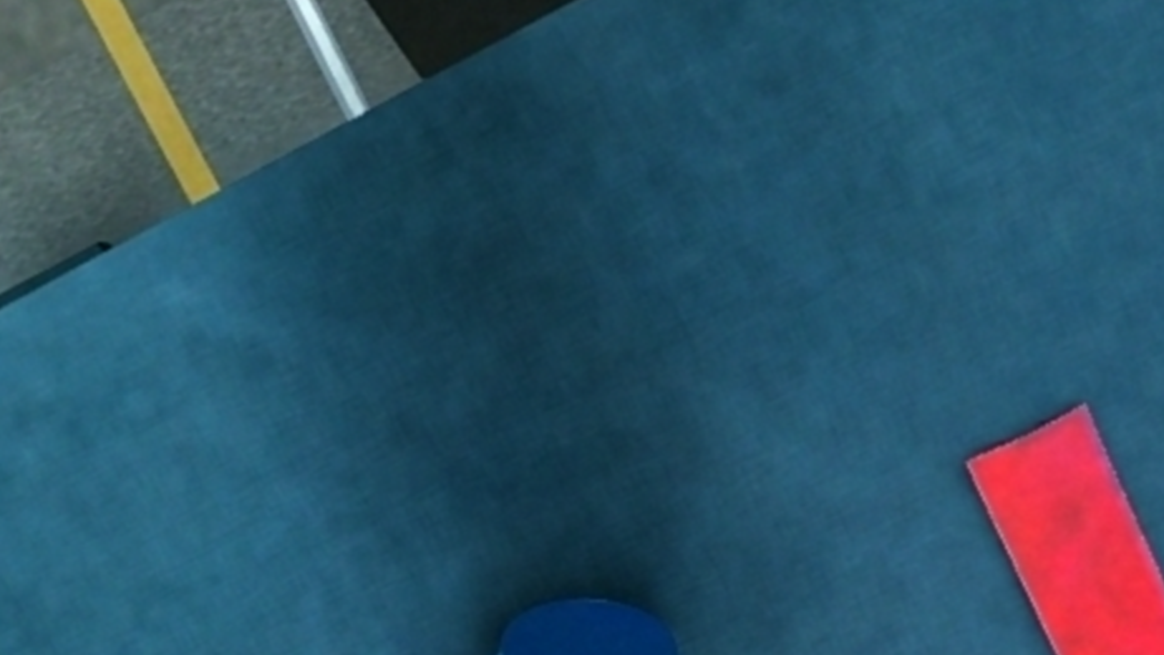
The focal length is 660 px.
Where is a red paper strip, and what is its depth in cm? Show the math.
Pixel: (1082, 535)
Opposite edges: (1027, 589), (1141, 535)
Size in pixels = √((1141 − 1027)² + (589 − 535)²) = 126 px
Real size ≈ 4.4 cm
Depth = focal length × real size ÷ size in pixels = 660 × 4.4 ÷ 126 = 23.0 cm
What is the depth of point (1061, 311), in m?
0.23
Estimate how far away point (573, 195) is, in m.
0.22
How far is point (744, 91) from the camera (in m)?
0.22
